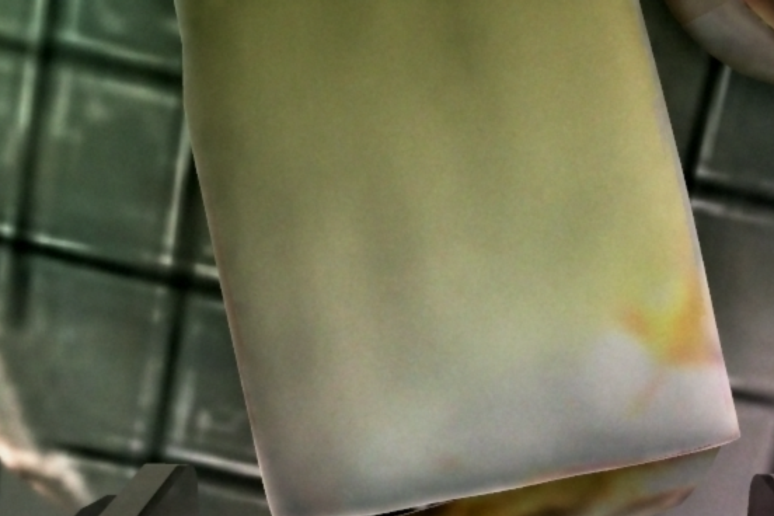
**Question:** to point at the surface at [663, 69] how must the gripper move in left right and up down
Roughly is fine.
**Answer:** 2 in right, 3 in up

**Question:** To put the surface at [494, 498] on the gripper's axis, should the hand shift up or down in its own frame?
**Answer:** down

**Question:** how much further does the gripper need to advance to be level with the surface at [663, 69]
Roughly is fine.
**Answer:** about 4 in

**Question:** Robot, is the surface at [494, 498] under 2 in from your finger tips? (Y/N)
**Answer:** N

